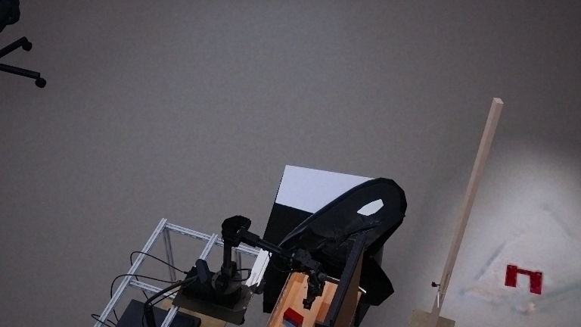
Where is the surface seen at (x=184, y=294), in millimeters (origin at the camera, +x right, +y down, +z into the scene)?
(-367, 451, 2631)

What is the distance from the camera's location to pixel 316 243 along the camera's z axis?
9.334 ft

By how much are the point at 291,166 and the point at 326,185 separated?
174 mm

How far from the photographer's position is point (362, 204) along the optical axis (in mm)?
2982

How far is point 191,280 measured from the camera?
2.295 m

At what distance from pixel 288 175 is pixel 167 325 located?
859 mm

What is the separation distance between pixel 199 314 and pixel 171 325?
390 mm

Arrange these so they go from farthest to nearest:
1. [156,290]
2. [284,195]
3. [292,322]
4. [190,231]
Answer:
[284,195]
[190,231]
[156,290]
[292,322]

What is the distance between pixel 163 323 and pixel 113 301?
19.9cm

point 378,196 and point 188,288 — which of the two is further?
point 378,196

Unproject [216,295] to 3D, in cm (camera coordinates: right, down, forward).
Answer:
(-25.1, 45.0, 259.8)

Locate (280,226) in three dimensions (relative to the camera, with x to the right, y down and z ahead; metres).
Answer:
(-0.040, 0.245, 2.961)

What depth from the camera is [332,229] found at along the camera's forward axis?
287.3 centimetres

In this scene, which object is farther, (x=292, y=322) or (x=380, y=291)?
(x=380, y=291)

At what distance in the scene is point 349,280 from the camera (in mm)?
2285

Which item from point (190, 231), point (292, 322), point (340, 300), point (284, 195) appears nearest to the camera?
point (340, 300)

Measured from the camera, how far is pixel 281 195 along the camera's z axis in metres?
3.067

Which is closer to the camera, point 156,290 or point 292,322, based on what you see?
point 292,322

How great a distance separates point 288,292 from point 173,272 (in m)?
0.636

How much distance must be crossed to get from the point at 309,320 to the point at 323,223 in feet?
1.382

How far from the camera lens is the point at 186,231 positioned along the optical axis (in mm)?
2889

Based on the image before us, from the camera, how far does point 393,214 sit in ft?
9.700

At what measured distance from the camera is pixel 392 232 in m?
2.931
